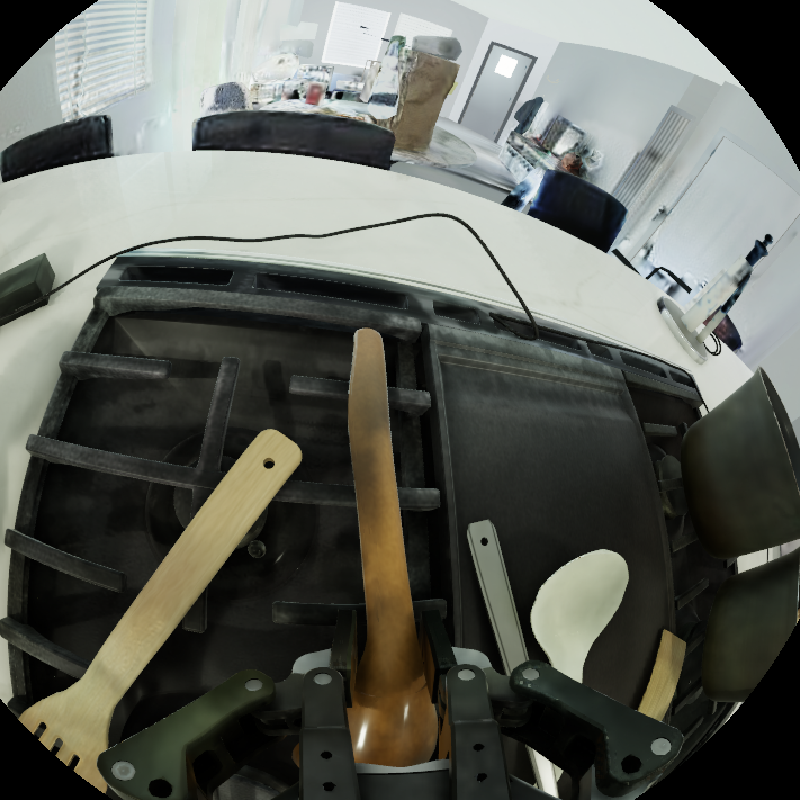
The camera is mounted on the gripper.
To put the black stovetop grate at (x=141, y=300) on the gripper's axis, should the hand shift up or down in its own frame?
Up
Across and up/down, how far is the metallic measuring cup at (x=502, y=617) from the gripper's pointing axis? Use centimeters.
Right 6.3 centimeters; down 2.2 centimeters
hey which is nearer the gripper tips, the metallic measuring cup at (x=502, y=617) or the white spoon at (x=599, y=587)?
The metallic measuring cup
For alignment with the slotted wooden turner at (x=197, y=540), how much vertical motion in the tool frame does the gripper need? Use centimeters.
Up 3.0 centimeters
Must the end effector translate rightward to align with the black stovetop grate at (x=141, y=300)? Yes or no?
No
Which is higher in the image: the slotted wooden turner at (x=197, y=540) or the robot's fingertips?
The slotted wooden turner at (x=197, y=540)
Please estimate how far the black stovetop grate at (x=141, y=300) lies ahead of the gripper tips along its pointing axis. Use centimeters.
7.1 centimeters
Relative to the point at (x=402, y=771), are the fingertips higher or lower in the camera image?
Higher
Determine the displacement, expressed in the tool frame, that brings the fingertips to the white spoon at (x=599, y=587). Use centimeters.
Right 13.8 centimeters; down 2.6 centimeters; forward 3.9 centimeters
